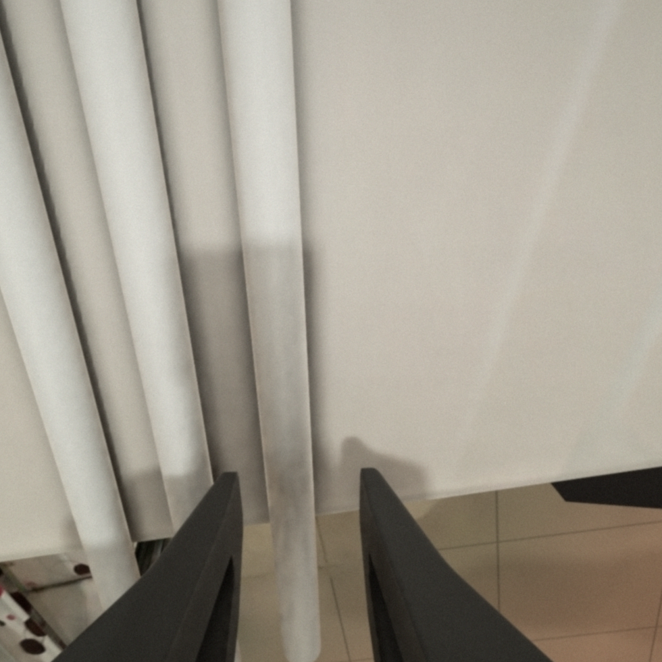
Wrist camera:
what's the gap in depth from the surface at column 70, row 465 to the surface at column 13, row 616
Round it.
24 in.
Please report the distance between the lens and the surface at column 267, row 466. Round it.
Roughly 5 in.
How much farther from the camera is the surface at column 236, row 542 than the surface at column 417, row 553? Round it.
By about 1 in.
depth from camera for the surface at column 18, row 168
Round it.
The surface at column 18, row 168 sits about 3 in away.
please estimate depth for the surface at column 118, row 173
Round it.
Maybe 3 in.
